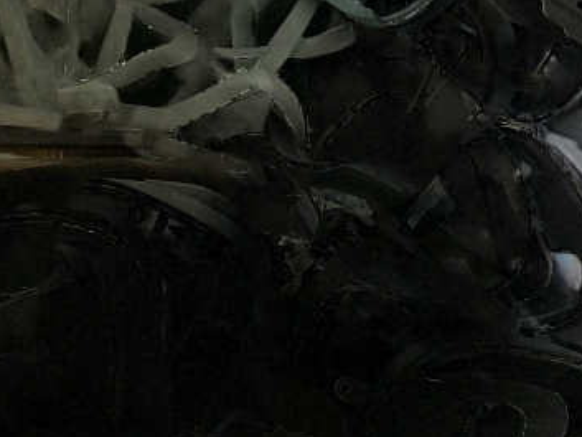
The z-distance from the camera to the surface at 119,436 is 475 millimeters.
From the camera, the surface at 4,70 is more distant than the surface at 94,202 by 167 millimeters.
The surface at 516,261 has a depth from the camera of 636 millimeters.
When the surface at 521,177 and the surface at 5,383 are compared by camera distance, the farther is the surface at 521,177.
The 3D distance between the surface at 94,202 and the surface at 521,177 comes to 282 millimeters.
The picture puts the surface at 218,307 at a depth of 539 millimeters.
